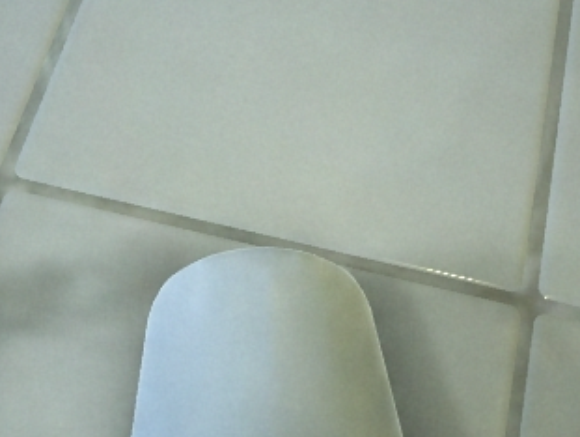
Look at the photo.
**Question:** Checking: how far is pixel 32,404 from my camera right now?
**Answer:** 128 millimetres

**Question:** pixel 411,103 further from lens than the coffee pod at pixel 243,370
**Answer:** yes

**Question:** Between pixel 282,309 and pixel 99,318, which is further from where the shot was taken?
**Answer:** pixel 99,318

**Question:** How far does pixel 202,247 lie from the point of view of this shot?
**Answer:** 144 millimetres

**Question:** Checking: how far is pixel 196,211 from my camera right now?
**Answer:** 147 millimetres

